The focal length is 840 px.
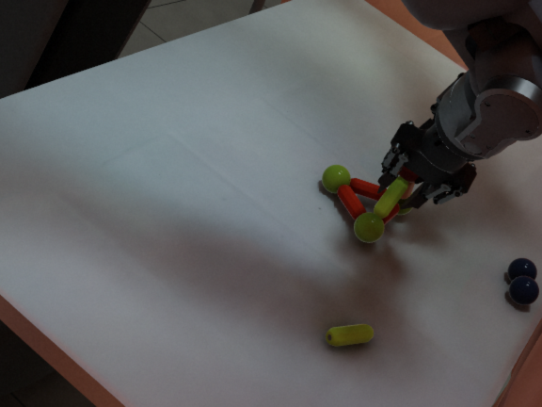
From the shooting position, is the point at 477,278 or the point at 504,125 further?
the point at 477,278

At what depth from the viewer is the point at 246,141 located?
3.334ft

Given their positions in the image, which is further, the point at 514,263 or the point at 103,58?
the point at 103,58

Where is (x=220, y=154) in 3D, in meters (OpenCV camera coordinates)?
(-0.059, -0.056, 0.976)

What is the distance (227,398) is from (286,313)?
0.132m

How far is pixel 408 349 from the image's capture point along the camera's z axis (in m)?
0.851

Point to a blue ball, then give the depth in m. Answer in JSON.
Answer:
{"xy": [526, 294], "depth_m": 0.962}

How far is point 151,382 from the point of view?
698 millimetres

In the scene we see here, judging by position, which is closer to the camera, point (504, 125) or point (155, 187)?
point (504, 125)

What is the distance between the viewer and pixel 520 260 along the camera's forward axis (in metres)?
0.998

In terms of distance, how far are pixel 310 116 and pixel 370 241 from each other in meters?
0.248

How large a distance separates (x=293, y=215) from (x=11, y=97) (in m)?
0.332

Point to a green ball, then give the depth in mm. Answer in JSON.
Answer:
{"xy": [365, 233], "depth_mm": 933}

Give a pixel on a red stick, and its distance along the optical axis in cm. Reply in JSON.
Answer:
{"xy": [356, 210], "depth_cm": 95.5}

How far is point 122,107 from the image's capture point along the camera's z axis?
38.19 inches

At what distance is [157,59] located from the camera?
1077mm

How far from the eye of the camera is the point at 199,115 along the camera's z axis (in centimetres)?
102.0

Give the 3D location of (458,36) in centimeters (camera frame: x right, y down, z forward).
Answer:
(15.0, -13.3, 66.4)

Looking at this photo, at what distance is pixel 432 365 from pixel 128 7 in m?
0.663

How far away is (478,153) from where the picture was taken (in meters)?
0.705

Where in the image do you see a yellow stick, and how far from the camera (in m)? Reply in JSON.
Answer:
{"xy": [390, 197], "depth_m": 0.933}
